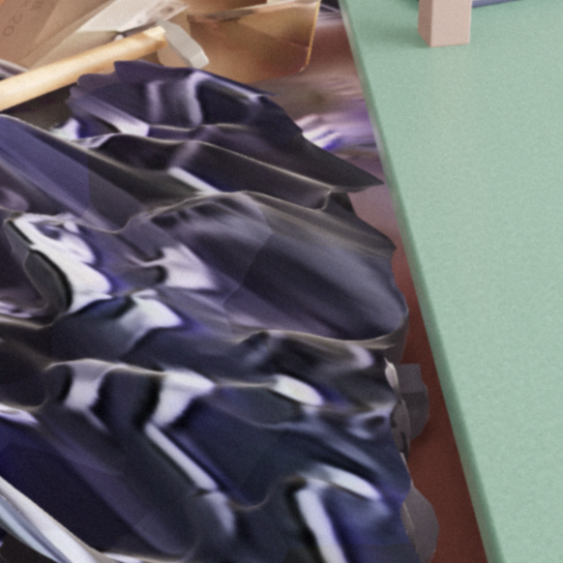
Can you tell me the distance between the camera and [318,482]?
0.711m

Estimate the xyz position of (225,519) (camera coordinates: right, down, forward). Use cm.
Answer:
(-2.8, 12.0, 70.5)

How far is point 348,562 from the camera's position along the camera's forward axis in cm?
66.9

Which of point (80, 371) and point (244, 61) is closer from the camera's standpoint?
point (80, 371)

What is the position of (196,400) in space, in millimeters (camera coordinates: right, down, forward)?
(-46, 65, 768)

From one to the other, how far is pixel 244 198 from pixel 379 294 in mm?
117

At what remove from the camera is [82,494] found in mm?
740

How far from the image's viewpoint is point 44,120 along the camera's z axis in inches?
42.29

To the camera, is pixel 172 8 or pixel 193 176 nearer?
pixel 193 176

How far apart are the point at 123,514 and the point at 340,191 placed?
1.110 feet

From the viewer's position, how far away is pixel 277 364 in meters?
0.800

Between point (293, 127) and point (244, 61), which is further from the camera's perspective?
point (244, 61)

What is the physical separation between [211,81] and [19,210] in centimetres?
20.1

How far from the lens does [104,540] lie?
0.720 m

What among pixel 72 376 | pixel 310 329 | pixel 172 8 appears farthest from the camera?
pixel 172 8

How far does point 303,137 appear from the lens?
3.400 feet

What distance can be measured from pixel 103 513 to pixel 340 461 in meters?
0.127

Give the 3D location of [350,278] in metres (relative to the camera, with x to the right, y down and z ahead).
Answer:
(0.044, -0.002, 0.888)

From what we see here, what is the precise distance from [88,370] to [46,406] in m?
0.032

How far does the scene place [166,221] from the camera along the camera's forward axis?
0.913m

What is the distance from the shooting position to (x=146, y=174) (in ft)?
3.218

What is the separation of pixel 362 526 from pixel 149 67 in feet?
1.742

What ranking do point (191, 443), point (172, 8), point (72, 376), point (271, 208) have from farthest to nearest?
1. point (172, 8)
2. point (271, 208)
3. point (72, 376)
4. point (191, 443)
